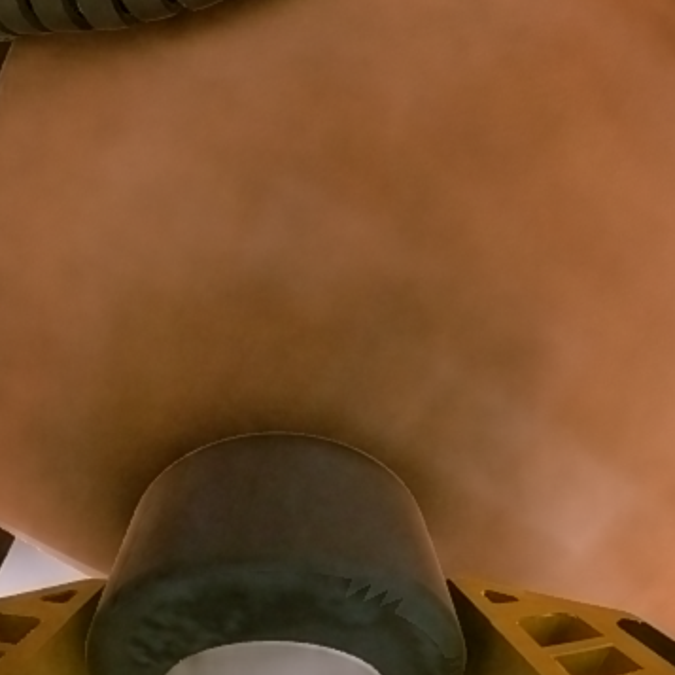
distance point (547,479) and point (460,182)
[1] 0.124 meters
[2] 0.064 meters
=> 2
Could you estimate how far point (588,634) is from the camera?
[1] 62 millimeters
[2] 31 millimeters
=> 1
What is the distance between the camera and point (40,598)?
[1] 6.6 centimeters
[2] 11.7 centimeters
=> 1
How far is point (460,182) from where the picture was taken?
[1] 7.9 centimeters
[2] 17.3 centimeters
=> 1
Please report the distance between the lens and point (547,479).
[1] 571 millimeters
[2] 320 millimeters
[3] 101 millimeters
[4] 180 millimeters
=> 3
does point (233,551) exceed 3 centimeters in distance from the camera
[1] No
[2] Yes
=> 2
